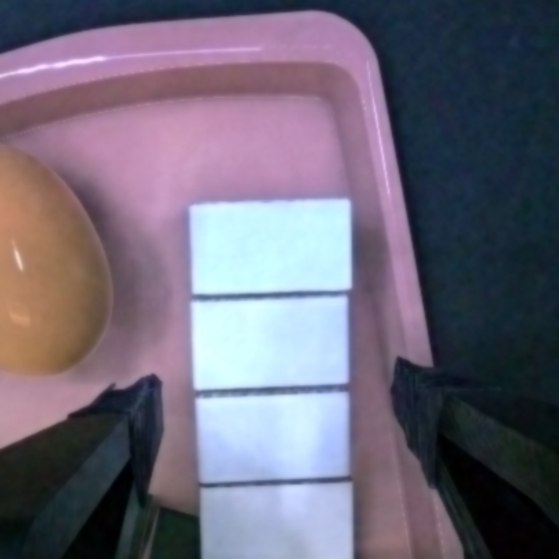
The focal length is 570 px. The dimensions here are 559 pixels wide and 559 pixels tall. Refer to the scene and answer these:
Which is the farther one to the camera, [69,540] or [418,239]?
[418,239]

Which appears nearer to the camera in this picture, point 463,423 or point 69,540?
point 69,540

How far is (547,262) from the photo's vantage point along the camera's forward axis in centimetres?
17.9

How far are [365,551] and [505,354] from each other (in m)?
0.074

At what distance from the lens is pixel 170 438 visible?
17.0 centimetres

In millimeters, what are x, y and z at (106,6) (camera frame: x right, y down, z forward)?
(-49, -77, 157)

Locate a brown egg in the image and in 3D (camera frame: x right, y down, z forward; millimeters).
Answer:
(44, 291), at (-52, 3, 124)

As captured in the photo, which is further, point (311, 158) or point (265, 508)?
point (311, 158)

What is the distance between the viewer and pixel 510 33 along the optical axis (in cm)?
17.0

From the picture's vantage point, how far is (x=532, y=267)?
17.9cm

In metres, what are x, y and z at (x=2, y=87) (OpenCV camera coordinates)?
(-0.073, -0.050, 0.145)

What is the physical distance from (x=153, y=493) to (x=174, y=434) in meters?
0.019

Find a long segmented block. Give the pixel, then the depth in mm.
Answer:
(257, 536), 138 mm

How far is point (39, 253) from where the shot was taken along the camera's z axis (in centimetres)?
12.3

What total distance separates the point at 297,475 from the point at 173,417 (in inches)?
1.92

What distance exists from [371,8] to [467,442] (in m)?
0.121

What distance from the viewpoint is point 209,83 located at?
6.12 inches

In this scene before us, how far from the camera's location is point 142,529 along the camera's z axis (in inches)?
5.97

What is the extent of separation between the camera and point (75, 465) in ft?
0.283
